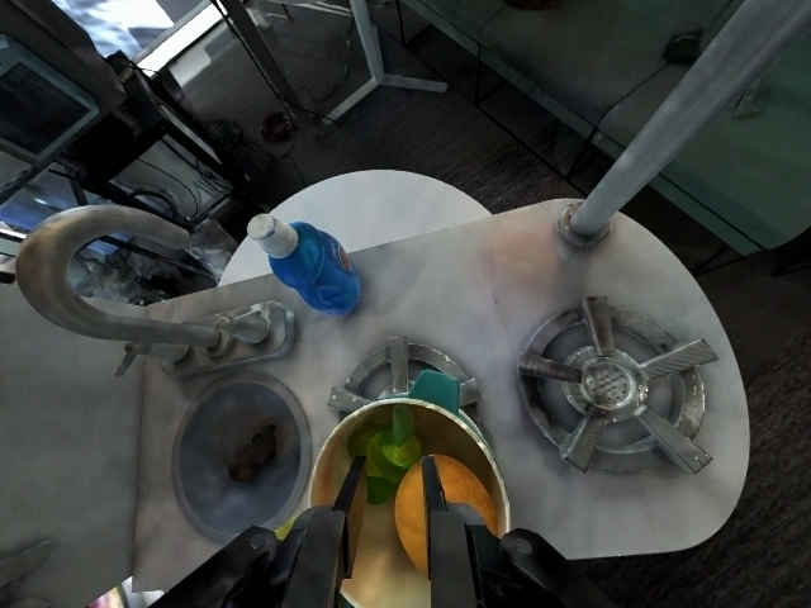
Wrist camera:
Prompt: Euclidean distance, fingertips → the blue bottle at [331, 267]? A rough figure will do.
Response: Something like 15 centimetres.

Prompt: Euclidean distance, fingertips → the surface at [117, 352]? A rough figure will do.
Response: Something like 36 centimetres.

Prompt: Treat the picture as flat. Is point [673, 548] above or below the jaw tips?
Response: In the picture, point [673, 548] is below the jaw tips.

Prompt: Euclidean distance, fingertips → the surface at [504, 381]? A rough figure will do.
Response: Something like 15 centimetres.

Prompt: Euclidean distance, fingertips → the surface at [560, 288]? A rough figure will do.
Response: Something like 22 centimetres.

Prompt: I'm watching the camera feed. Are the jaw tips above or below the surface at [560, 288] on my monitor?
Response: The jaw tips appear below the surface at [560, 288] in the picture.

